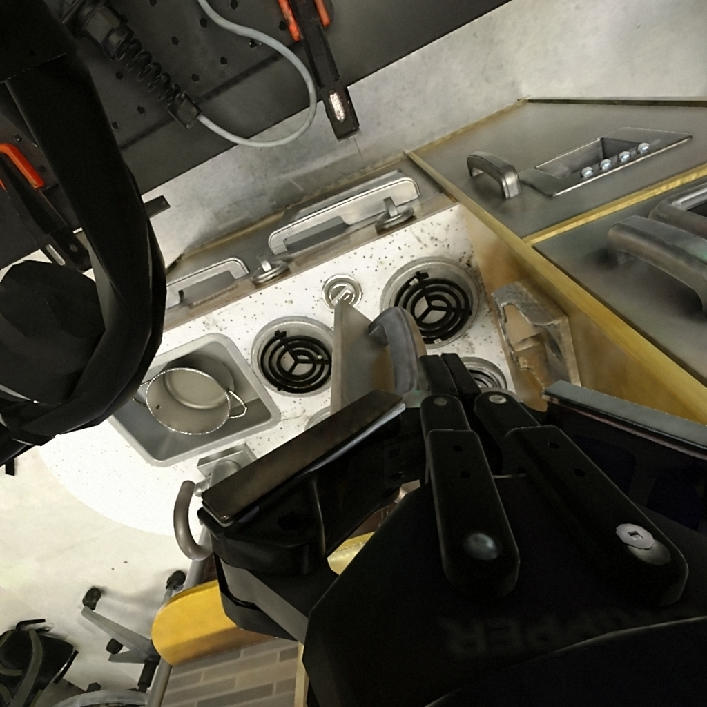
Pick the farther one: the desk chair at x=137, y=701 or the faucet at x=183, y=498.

the desk chair

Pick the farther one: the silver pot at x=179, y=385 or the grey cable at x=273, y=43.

the silver pot

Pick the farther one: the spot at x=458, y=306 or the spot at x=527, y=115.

the spot at x=527, y=115

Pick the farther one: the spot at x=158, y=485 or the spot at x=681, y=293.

the spot at x=158, y=485

